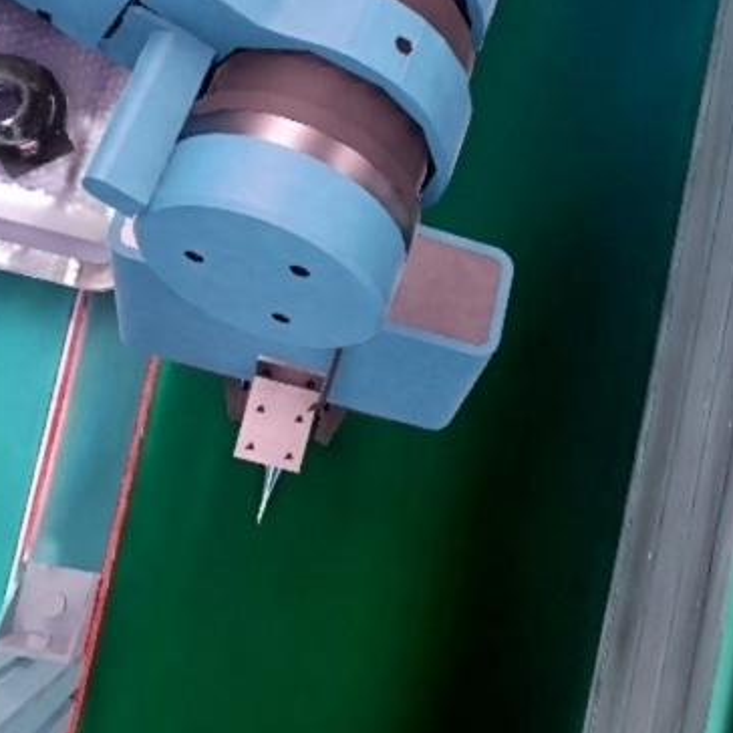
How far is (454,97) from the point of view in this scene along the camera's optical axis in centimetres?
25.1

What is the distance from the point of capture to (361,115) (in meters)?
0.238

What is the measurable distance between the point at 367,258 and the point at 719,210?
1.359 feet

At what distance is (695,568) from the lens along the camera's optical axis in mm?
567

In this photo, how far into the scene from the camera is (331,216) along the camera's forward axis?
0.225 metres

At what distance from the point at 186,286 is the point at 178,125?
0.122 ft

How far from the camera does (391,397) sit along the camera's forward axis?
459 millimetres

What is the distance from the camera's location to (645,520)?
568 millimetres

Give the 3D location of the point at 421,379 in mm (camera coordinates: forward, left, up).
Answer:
(436, -22, -5)

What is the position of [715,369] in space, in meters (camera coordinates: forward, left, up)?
(0.582, -0.189, -0.001)

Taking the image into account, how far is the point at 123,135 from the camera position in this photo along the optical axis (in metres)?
0.233

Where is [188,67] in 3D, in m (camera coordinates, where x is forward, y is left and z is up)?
(0.243, 0.036, 0.062)

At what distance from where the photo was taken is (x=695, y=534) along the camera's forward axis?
22.43 inches

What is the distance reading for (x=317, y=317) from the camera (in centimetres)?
25.1
